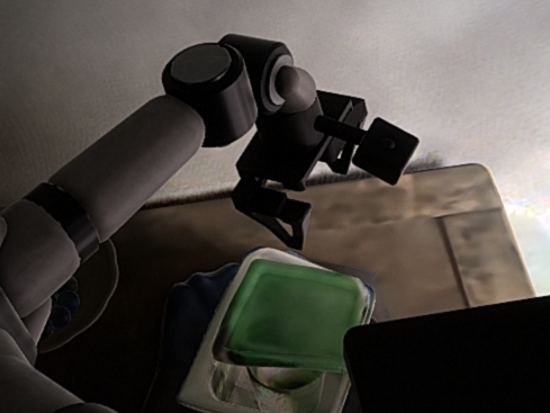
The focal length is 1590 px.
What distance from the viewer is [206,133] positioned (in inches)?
47.28

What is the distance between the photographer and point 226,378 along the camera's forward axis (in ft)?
5.101

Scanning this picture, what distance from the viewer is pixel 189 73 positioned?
3.896 feet

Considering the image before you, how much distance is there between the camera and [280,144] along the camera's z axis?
1.322 m

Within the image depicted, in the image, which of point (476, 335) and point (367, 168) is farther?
point (367, 168)

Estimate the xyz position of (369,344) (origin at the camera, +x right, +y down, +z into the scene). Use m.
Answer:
(0.036, 0.052, 0.602)

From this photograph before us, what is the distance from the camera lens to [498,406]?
58.1 centimetres

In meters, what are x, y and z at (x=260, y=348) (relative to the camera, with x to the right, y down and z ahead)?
(-0.014, 0.135, 1.514)

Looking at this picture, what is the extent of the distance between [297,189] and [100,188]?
0.769ft

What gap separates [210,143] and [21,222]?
17.4 cm

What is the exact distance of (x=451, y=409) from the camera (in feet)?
1.905

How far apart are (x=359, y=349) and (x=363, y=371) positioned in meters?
0.011

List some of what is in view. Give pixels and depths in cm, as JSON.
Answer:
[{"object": "green lid", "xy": [262, 304], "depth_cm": 155.1}]

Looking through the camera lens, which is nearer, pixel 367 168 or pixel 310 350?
pixel 367 168

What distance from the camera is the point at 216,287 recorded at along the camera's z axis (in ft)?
5.410

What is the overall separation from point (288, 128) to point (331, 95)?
0.259 ft

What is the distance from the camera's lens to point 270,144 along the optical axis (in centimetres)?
132.8

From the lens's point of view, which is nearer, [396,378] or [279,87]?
[396,378]
